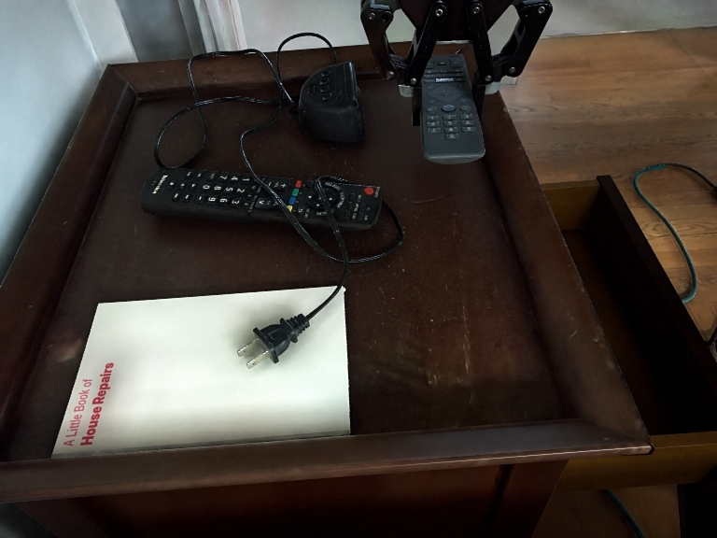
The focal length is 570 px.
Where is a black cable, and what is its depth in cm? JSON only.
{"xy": [289, 331], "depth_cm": 39.3}
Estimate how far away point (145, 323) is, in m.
0.42
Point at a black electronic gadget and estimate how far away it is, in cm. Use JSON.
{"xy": [330, 101], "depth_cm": 56.0}
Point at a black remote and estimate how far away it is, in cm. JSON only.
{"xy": [240, 199], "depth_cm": 48.7}
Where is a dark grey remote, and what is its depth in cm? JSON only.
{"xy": [443, 102], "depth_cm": 47.3}
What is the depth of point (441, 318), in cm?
42.4
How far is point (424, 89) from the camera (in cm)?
49.2
